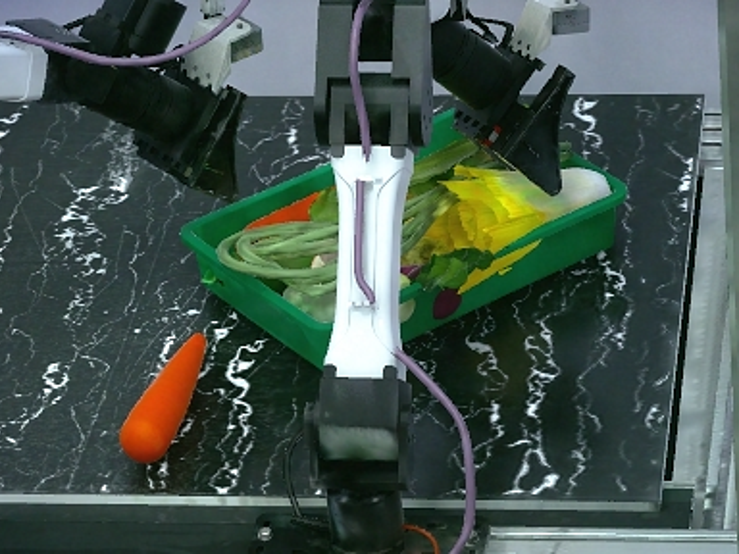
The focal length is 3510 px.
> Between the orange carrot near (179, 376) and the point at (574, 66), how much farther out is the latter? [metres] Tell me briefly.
Roughly 0.5 m.
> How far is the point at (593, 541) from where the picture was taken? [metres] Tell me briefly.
Looks like 2.9 m.
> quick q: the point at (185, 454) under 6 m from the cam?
Yes.
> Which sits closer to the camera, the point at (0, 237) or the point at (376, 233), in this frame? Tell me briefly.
Looks like the point at (376, 233).
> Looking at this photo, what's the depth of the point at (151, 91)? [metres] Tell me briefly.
Roughly 3.2 m from the viewpoint.
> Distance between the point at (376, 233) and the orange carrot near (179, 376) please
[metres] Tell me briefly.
About 0.3 m, straight-line.
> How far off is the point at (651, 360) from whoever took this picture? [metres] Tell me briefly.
Roughly 3.2 m.
